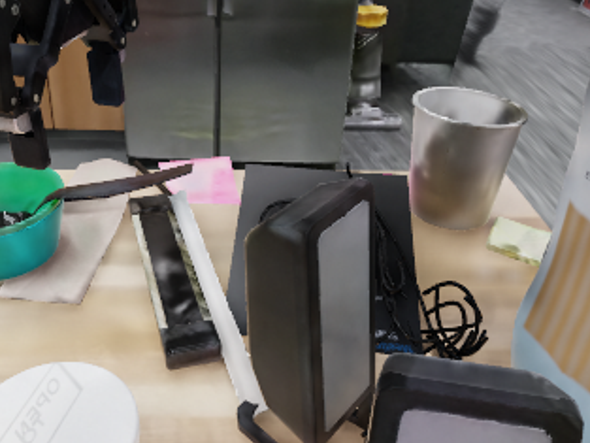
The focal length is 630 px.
<question>What is the depth value of the black utensil located at (136, 181)?</question>
<answer>49.5 cm</answer>
<question>Straight-line distance, the black speaker located at (311, 383) to the silver-grey cup located at (455, 196)?</question>
<answer>30.7 cm</answer>
<question>Find the depth of the silver-grey cup located at (455, 196).</question>
<answer>58.4 cm</answer>
<question>I need to know which is nearer the camera, the black speaker located at (311, 383) or the surface at (80, 213).</question>
<answer>the black speaker located at (311, 383)</answer>
<question>camera to the surface at (398, 383) distance pls</question>
<answer>21.3 cm</answer>
<question>what depth is the surface at (115, 302) at</question>
<answer>48.6 cm</answer>
<question>Work out how far the surface at (487, 246) is from the camera's viewpoint.</question>
<answer>58.6 cm</answer>
<question>Which is farther away in this picture, the surface at (44, 374) or the surface at (381, 393)?</question>
<answer>the surface at (44, 374)</answer>
